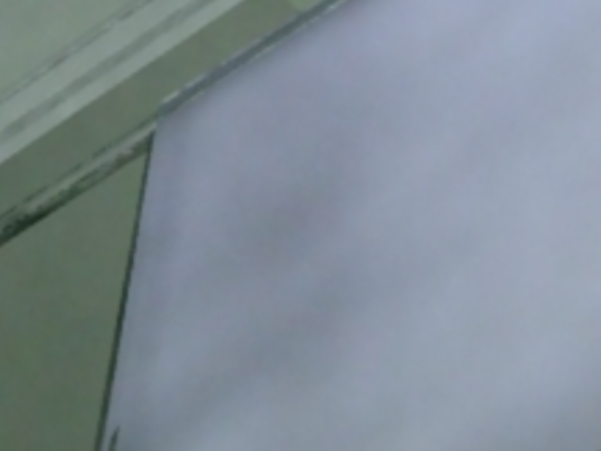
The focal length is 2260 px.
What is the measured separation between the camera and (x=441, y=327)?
86.17 inches

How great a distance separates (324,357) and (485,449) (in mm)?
323

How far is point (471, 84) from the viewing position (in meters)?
2.471

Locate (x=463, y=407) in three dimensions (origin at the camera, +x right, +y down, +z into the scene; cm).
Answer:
(14.9, 16.7, 207.4)

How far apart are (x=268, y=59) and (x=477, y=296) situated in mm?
755

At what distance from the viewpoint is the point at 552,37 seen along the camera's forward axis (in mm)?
2426

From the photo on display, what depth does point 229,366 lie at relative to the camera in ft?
7.893

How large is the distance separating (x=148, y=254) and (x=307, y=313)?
0.388 meters

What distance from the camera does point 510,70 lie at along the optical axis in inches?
95.90

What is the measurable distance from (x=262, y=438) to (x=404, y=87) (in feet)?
1.641

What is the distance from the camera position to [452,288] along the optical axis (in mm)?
2222

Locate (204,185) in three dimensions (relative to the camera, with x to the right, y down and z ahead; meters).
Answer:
(-0.116, -0.049, 2.734)

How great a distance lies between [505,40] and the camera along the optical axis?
248.9cm

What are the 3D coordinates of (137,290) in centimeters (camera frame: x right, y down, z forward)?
(-19.1, 7.7, 266.3)

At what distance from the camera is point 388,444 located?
6.939ft

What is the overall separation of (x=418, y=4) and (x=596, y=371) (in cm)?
81.5

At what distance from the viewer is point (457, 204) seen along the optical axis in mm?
2322
